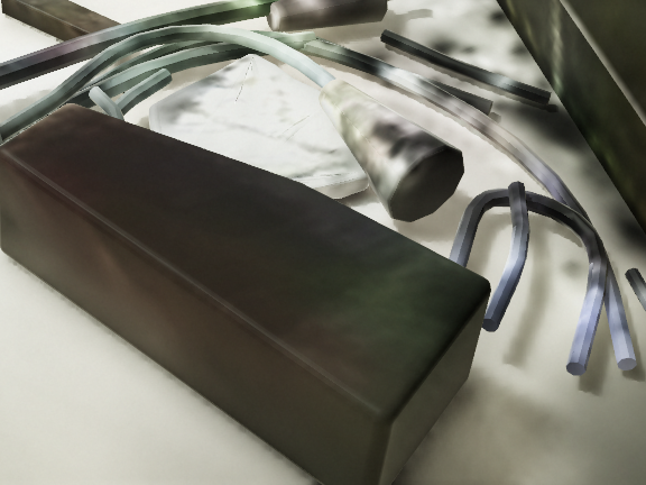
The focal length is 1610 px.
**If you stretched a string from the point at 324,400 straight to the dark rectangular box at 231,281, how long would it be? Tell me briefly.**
Looks like 4.6 centimeters.

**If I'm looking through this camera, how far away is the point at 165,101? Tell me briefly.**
57.3 centimeters or so.

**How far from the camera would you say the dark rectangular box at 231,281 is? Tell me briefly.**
Roughly 46.6 centimeters from the viewpoint.

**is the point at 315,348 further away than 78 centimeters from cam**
No.

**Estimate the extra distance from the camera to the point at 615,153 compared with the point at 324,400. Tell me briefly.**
Something like 12.9 centimeters.

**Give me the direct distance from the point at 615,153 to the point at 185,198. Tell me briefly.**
About 17.2 centimeters apart.

